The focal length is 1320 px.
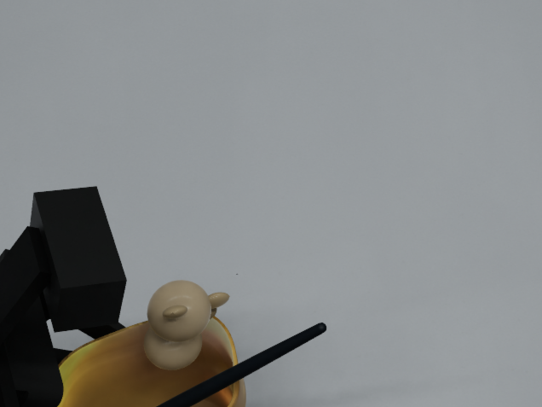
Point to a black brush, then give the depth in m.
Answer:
(189,398), 0.545 m

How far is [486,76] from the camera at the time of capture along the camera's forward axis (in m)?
0.769

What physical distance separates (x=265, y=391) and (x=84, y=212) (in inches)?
8.68

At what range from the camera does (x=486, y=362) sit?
653mm

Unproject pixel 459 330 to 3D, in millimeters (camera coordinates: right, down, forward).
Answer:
(95, 64, 664)

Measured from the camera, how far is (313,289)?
2.233 ft

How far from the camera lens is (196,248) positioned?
2.289ft

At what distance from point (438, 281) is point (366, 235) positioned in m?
0.047

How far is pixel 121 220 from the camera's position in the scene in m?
0.710

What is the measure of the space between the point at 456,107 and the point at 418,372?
177 mm

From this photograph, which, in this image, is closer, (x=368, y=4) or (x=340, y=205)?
(x=340, y=205)

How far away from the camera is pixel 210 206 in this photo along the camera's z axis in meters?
0.715

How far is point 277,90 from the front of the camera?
0.765m

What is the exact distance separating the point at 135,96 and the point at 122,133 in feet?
0.092

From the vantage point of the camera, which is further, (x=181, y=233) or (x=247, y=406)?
(x=181, y=233)

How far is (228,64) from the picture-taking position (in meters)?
0.778

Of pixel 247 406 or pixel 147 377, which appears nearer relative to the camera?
pixel 147 377

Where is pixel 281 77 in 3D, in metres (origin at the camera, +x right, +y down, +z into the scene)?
(0.006, -0.073, 0.771)
